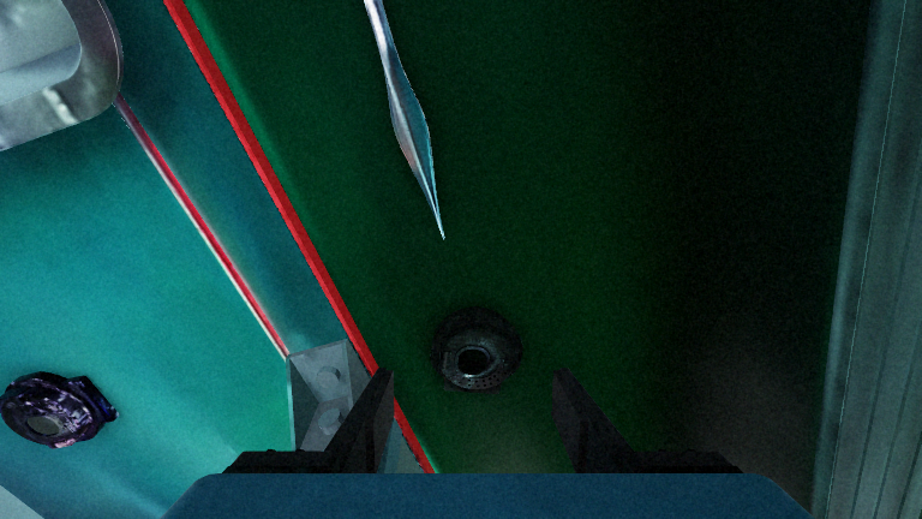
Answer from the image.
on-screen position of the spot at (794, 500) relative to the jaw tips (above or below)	below
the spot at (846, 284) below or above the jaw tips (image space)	above
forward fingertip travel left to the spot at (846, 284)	0.03 m
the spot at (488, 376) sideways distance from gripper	0.01 m to the right
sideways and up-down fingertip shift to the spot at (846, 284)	0.19 m to the right; 0.04 m up
